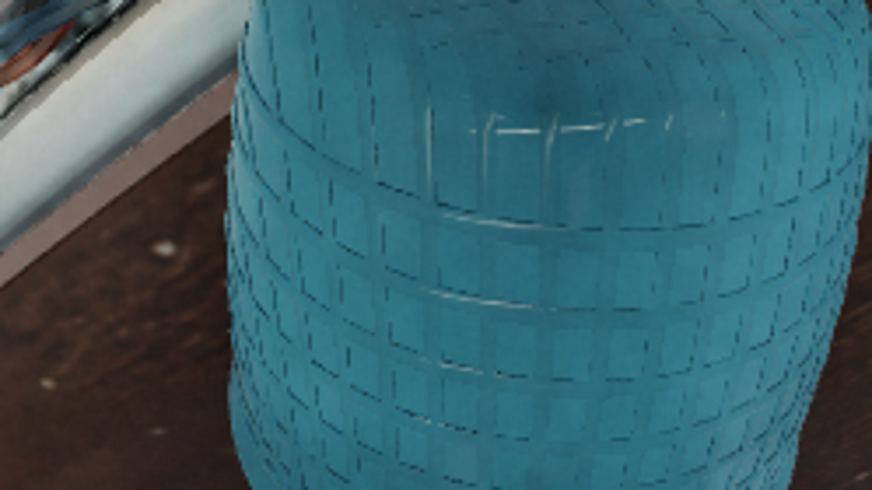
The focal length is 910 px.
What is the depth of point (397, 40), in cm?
3.9
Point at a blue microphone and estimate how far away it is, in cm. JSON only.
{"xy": [548, 173], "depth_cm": 3.8}
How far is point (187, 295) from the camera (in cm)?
9.8
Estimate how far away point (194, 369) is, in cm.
10.5
